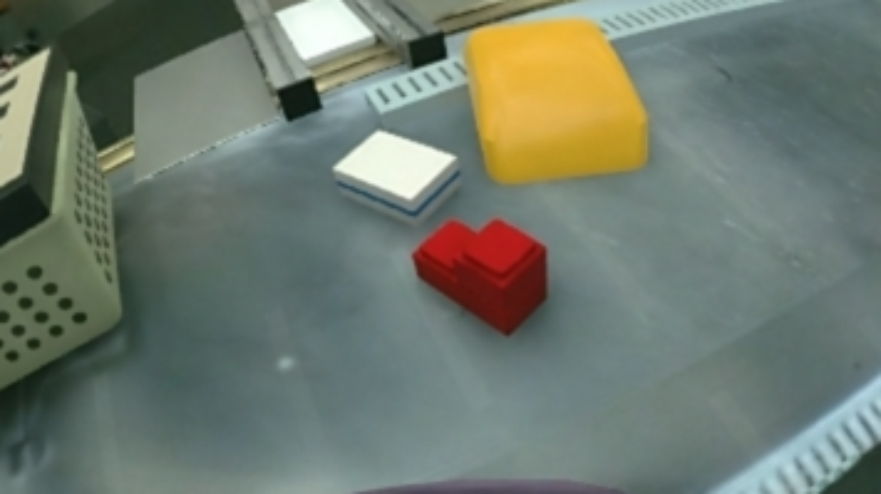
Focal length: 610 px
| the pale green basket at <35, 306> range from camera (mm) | 293 |
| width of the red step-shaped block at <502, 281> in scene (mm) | 66 |
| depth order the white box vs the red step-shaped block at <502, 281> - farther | white box |
